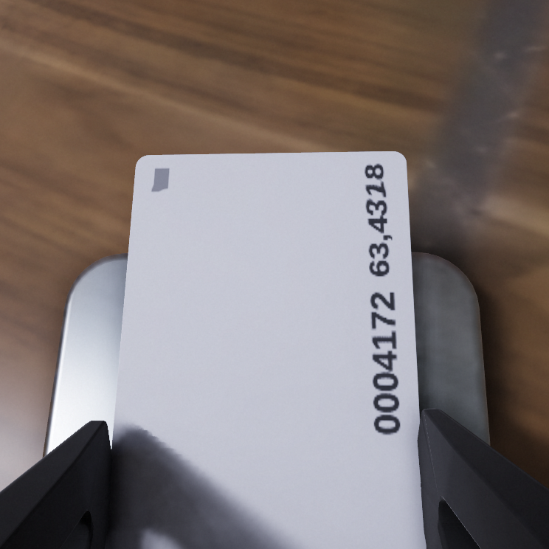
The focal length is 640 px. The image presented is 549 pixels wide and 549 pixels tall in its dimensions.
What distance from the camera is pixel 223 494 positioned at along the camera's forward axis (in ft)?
0.360

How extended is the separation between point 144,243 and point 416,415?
6.0cm

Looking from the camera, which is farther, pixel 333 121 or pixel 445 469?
pixel 333 121

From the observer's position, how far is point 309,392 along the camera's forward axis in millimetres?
114

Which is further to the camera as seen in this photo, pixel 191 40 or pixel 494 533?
pixel 191 40

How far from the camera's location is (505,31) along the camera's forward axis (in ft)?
0.619

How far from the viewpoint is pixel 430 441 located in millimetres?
102

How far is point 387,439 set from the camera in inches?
4.36

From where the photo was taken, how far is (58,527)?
0.084 m

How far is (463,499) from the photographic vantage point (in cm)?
8.6

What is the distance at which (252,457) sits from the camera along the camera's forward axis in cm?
11.1

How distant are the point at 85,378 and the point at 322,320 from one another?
0.058 m

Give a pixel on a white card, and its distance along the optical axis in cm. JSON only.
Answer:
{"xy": [209, 462], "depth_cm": 11.1}

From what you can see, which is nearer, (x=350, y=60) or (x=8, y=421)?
(x=8, y=421)

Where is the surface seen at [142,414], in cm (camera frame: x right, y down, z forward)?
(-2.4, 2.5, 11.4)

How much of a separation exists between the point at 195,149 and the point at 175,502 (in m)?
0.107

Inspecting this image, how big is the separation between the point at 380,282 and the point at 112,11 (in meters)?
0.142

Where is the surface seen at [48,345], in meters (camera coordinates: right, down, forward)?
(-0.060, 0.019, 0.169)
